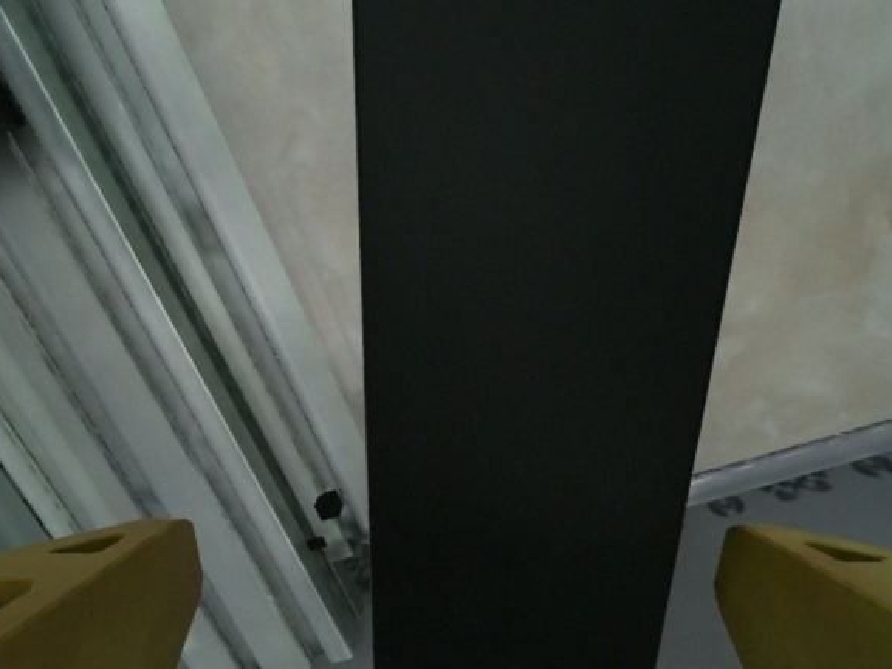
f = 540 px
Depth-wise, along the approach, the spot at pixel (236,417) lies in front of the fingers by 11.4 cm.
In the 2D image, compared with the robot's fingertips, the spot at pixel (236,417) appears higher.
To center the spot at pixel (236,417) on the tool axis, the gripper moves 7.5 cm left and 4.1 cm down.
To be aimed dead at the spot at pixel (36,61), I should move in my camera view up.
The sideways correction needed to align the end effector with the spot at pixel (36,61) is 12.0 cm left.
